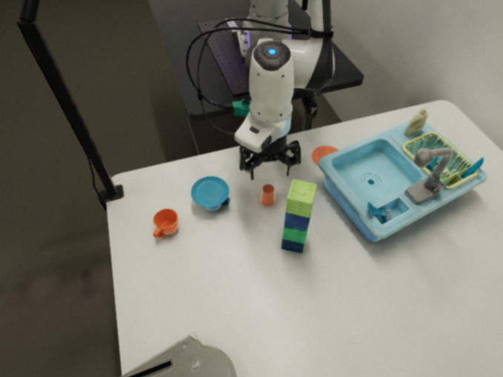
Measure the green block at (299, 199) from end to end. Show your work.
True size ≈ 7.3 cm
Edges: (296, 214), (304, 181)
Apparent size = sqrt((304 - 296)^2 + (214 - 181)^2) = 34 px
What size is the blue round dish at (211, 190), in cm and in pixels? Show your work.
True size ≈ 9.7 cm
Edges: (191, 191), (228, 191)
Apparent size = 228 - 191 = 37 px
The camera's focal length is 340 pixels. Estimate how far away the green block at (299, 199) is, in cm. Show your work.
Distance from the camera = focal length * true size / apparent size = 340 * 7.3 / 34 = 73.0 cm
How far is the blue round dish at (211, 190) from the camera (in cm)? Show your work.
Distance from the camera = focal length * true size / apparent size = 340 * 9.7 / 37 = 89.1 cm
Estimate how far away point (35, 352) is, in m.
1.266
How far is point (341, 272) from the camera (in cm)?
83.5
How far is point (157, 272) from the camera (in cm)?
80.7
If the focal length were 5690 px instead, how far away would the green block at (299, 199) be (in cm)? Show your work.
Distance from the camera = focal length * true size / apparent size = 5690 * 7.3 / 34 = 1221.7 cm
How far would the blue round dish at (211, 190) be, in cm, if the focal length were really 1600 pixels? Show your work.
Distance from the camera = focal length * true size / apparent size = 1600 * 9.7 / 37 = 419.5 cm
